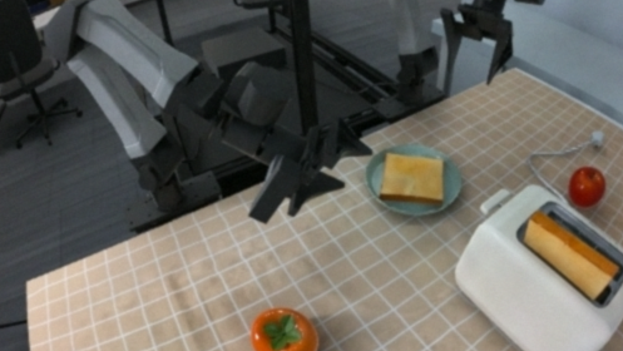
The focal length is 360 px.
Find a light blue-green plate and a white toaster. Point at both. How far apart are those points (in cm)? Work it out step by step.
Light blue-green plate: pixel (449, 172), depth ≈ 67.8 cm
White toaster: pixel (543, 320), depth ≈ 32.2 cm
Difference across the image ≈ 13.3 cm
Depth difference = 67.8 − 32.2 = 35.6 cm
Straight-line distance = √(difference across the image² + depth difference²) = √(13.3² + 35.6²) = 38.0 cm
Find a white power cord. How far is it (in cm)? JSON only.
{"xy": [594, 136], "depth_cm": 69.7}
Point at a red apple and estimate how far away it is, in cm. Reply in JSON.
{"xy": [583, 179], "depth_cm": 55.0}
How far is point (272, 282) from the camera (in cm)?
50.8
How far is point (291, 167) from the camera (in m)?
0.40
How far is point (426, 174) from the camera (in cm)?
65.3
